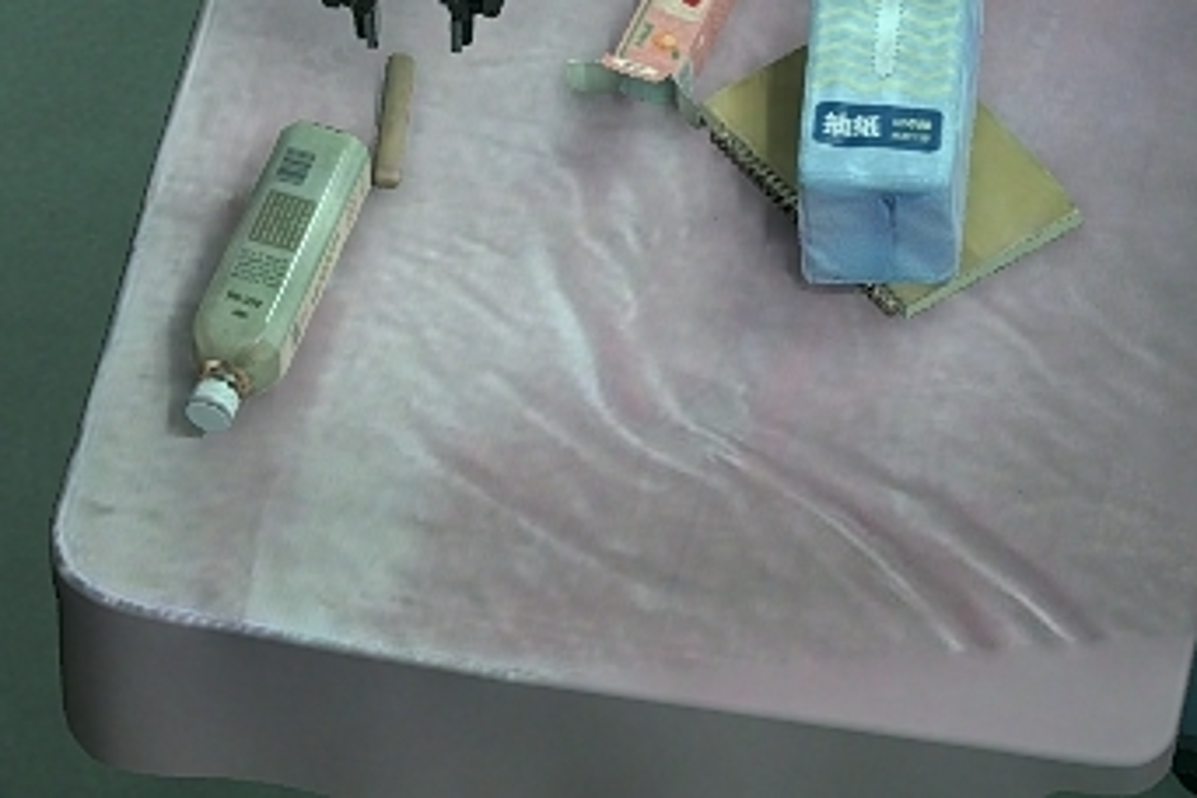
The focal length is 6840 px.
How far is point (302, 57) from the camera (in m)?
4.44
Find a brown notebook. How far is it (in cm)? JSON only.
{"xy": [1006, 225], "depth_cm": 433.3}
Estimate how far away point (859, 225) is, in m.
4.27
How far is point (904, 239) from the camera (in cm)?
427.8
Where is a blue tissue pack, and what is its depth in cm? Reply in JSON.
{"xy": [883, 229], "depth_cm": 427.3}
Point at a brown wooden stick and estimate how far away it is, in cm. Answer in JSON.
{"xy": [393, 138], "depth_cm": 438.3}
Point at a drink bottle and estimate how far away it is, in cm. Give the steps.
Location: (239, 295)
Edges: (231, 240), (324, 282)
Apparent size = √((324 − 231)² + (282 − 240)²) = 102 px
True size ≈ 6.6 cm
Distance = focal length × true size / apparent size = 6840 × 6.6 / 102 = 442.6 cm
